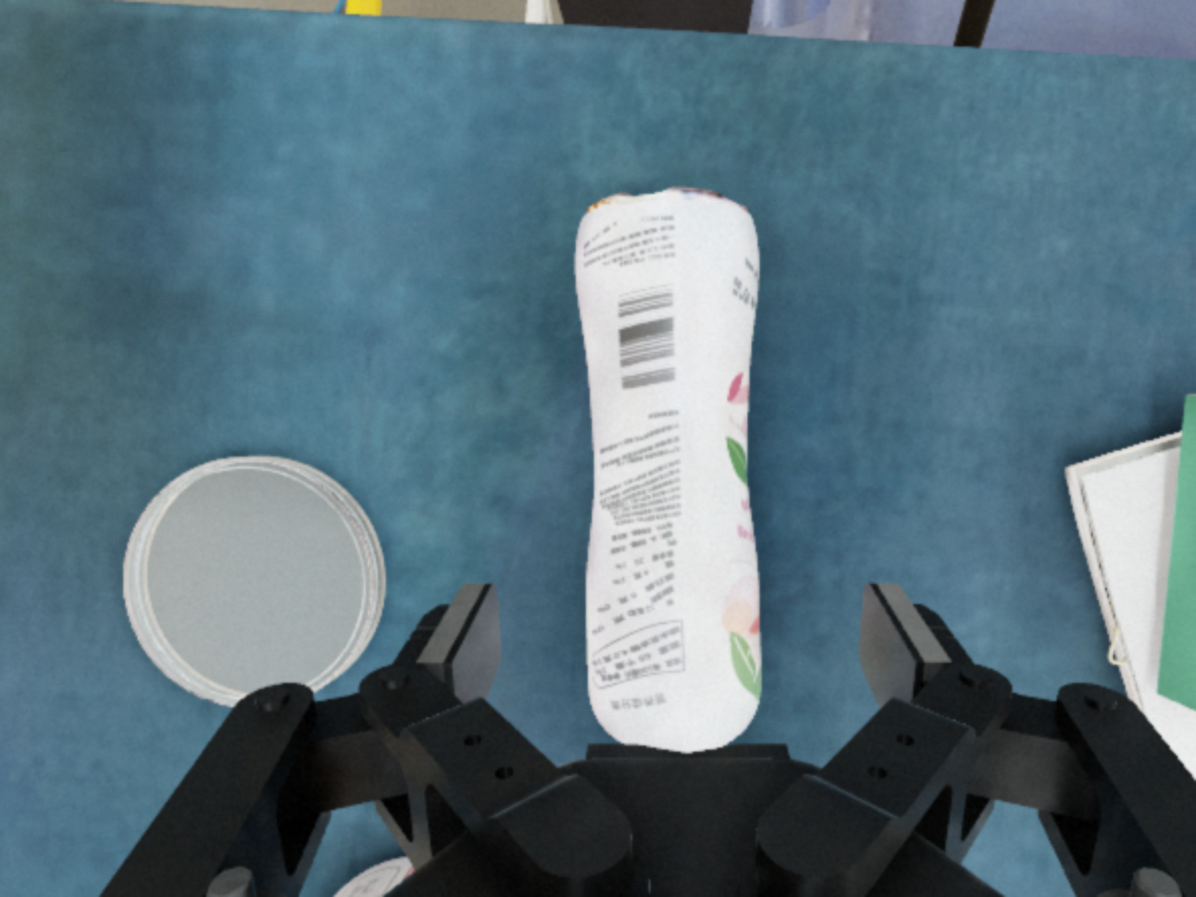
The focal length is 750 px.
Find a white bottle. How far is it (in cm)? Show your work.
Pixel: (649, 530)
Opposite edges: (594, 470), (747, 469)
Size in the image = √((747 − 594)² + (470 − 469)²) = 153 px
True size ≈ 5.3 cm
Distance from the camera = focal length × true size / size in the image = 750 × 5.3 / 153 = 26.0 cm
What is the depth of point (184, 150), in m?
0.296
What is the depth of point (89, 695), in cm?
30.8
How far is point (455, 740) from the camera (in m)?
0.107
